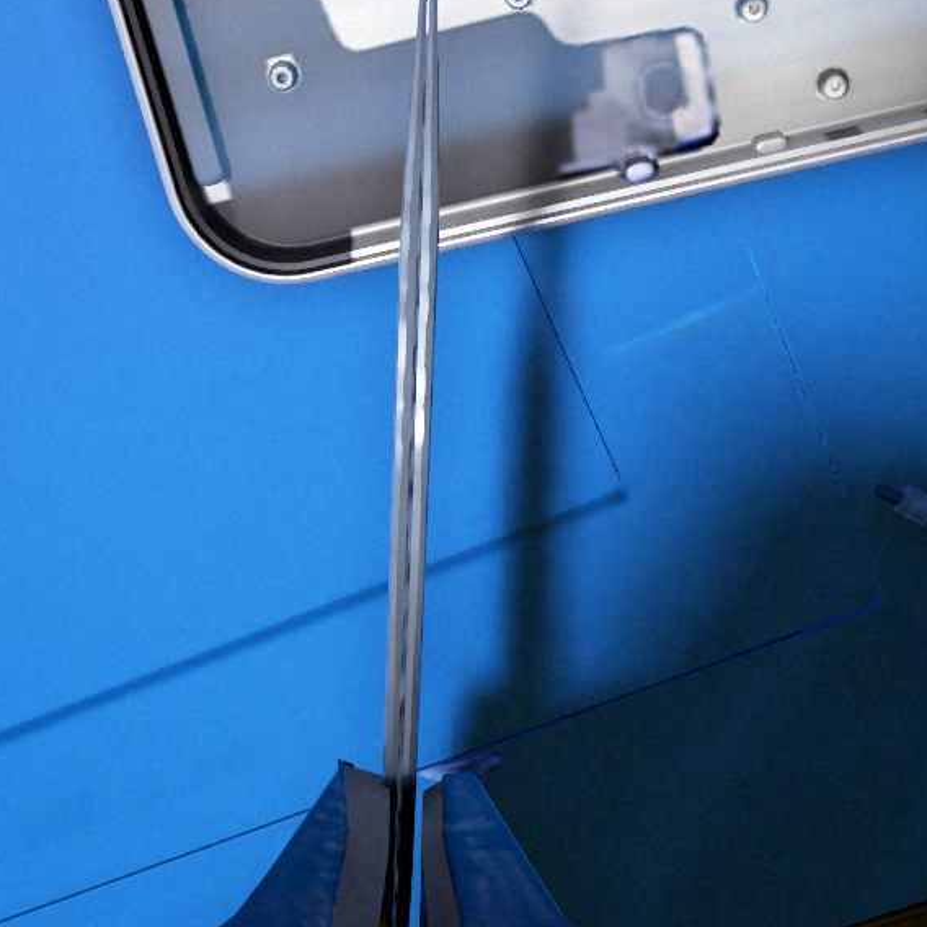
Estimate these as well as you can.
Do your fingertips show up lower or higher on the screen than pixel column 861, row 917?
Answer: In the picture, the fingertips appear higher than pixel column 861, row 917.
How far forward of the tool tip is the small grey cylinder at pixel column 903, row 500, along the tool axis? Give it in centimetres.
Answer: I'd say 3.2 cm.
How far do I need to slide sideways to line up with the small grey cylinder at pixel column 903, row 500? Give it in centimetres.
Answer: It comes to 5.0 cm right.
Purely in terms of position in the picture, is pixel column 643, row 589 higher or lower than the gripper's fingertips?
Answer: Pixel column 643, row 589 is higher in the picture.
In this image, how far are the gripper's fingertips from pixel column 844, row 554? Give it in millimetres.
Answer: Something like 57 mm.
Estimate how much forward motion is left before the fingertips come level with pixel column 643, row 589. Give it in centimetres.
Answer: I'd say 3.1 cm.
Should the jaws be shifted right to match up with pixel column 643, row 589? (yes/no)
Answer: yes
